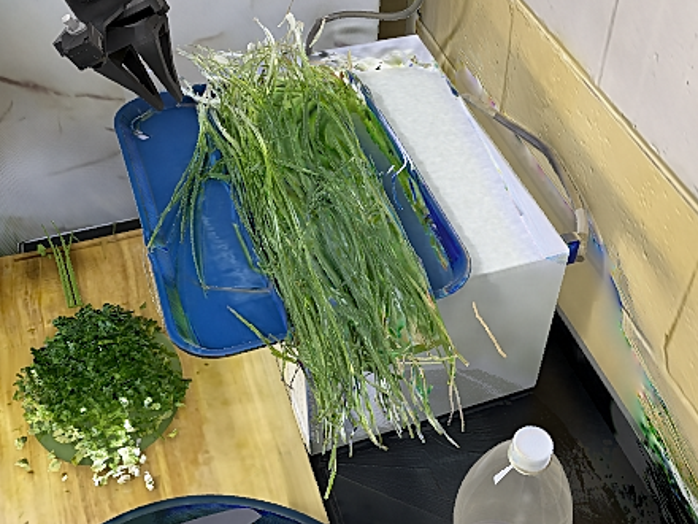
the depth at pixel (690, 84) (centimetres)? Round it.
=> 72
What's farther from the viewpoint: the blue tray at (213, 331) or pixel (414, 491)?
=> pixel (414, 491)
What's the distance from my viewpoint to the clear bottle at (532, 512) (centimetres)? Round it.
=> 65
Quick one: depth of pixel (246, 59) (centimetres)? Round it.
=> 102
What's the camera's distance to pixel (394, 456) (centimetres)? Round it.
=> 100
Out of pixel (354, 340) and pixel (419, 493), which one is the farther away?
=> pixel (419, 493)
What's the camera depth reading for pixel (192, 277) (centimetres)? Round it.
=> 83
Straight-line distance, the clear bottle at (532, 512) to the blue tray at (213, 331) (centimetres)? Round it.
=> 32
